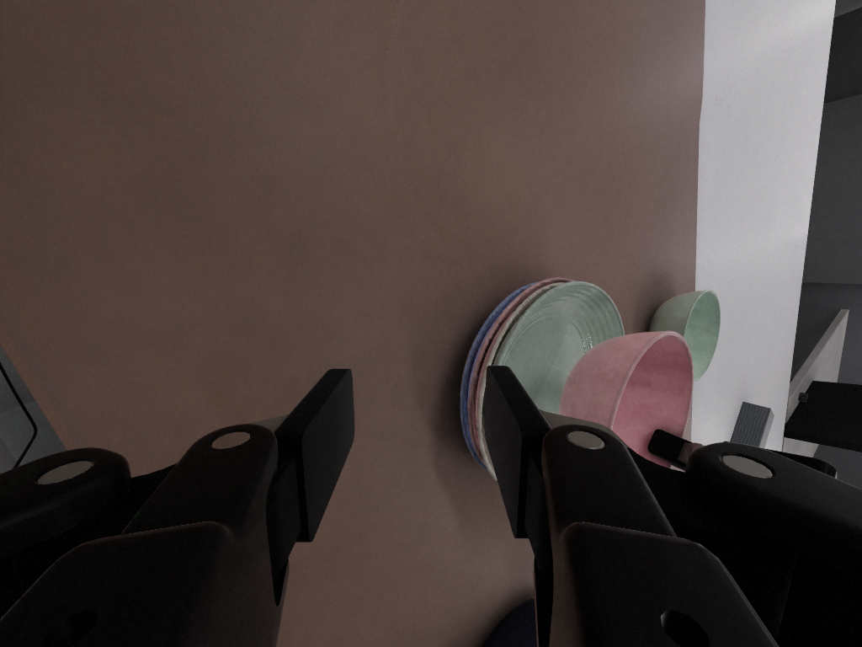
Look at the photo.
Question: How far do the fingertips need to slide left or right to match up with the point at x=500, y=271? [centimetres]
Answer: Right by 7.1 centimetres

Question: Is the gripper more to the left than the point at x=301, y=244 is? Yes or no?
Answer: No

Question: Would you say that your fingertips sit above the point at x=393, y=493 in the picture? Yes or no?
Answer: Yes

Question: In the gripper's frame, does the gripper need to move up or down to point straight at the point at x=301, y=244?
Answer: Up

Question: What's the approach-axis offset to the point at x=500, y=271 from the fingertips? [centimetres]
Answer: 24.6 centimetres

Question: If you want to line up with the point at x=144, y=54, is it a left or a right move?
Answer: Left

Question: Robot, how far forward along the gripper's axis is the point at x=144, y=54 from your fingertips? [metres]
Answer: 0.106 metres

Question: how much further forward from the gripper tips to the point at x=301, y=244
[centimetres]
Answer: 14.3 centimetres

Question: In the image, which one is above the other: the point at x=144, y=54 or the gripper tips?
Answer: The point at x=144, y=54

